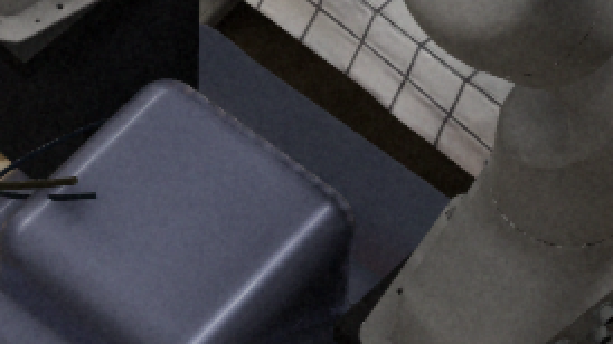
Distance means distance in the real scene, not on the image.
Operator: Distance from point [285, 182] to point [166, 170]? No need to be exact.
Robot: 0.1 m
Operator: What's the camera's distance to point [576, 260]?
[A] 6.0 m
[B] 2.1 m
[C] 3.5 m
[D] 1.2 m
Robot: [B]
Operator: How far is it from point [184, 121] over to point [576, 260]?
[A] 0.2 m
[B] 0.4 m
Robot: [B]
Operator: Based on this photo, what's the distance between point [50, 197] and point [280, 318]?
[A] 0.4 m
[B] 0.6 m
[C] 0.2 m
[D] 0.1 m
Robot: [C]
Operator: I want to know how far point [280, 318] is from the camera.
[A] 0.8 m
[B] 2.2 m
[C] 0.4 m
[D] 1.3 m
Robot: [B]
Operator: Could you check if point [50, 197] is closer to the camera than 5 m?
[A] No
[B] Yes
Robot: [B]
